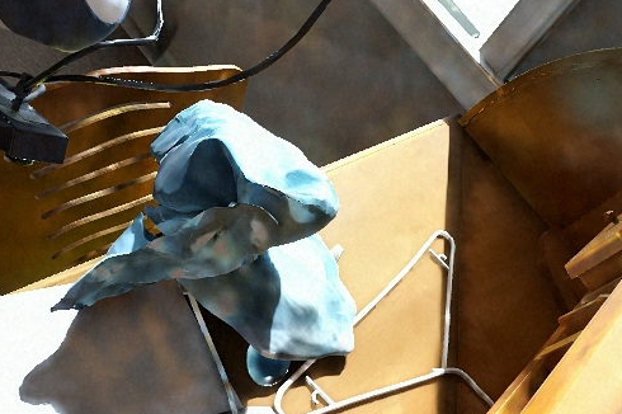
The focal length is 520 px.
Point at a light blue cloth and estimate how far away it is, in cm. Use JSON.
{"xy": [238, 173], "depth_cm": 48.7}
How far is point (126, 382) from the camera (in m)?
0.509
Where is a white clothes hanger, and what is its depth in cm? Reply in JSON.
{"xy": [304, 368], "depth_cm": 59.9}
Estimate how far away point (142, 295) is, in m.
0.558
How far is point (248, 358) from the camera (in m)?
0.574
